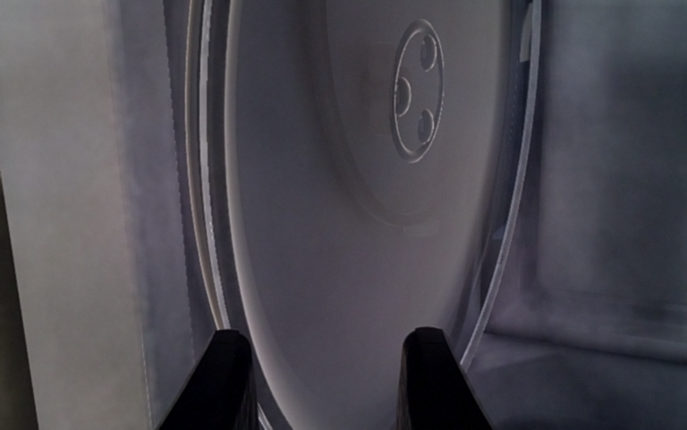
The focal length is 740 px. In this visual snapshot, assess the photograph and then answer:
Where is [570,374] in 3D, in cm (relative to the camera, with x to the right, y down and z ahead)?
(10.5, 7.3, 33.9)

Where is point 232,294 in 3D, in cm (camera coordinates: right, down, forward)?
(-2.1, 1.5, 14.1)

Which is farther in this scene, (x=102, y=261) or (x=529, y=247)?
(x=529, y=247)

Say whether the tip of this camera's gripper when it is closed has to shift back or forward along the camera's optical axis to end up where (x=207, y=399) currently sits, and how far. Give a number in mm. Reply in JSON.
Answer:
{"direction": "back", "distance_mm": 20}

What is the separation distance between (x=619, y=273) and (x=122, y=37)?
294 millimetres

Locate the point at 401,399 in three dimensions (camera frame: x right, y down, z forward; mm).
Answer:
(8, 26, 102)

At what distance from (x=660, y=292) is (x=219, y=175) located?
0.279m

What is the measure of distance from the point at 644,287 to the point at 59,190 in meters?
0.295

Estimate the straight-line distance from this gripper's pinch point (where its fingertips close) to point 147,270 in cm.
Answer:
4.2

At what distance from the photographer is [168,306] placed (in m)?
0.136

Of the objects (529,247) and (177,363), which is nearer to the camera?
(177,363)

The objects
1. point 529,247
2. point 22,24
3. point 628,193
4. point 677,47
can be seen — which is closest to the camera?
point 22,24

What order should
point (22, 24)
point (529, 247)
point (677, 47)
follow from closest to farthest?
point (22, 24), point (677, 47), point (529, 247)

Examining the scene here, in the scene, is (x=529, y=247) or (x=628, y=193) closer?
(x=628, y=193)

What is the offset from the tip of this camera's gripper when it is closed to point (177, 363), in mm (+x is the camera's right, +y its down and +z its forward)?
(-29, 4, 33)

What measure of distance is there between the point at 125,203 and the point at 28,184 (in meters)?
0.022

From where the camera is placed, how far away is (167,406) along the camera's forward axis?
13.8 centimetres

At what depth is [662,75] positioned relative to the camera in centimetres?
32.4

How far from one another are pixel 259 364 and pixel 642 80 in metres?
0.247

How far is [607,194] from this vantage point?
346 mm

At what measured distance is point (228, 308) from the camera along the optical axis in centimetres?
14.1

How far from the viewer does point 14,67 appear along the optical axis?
12.7 centimetres

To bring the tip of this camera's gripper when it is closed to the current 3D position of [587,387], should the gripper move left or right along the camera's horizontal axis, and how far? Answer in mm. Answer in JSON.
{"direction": "right", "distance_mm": 111}

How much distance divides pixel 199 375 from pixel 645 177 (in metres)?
0.294

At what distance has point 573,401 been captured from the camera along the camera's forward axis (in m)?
0.315

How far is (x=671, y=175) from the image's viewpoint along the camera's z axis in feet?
1.091

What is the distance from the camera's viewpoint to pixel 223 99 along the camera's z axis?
0.428ft
